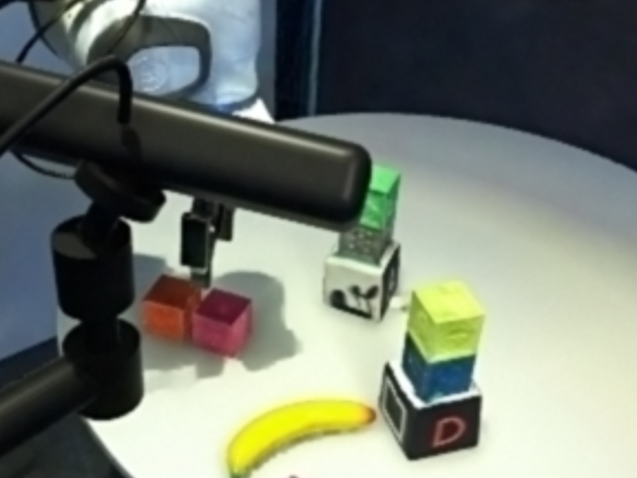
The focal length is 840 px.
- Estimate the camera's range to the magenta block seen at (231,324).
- Approx. 97.2 cm.
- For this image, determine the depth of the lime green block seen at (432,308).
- Approx. 81.5 cm.
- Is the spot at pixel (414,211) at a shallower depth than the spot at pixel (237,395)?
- No.
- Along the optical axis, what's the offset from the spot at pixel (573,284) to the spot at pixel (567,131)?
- Approx. 50.7 cm.
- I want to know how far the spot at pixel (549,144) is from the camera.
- Approx. 149.6 cm.
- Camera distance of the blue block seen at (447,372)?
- Approx. 84.4 cm.
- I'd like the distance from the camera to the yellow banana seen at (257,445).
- Approx. 85.8 cm.
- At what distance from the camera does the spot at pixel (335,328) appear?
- Approx. 105.8 cm.
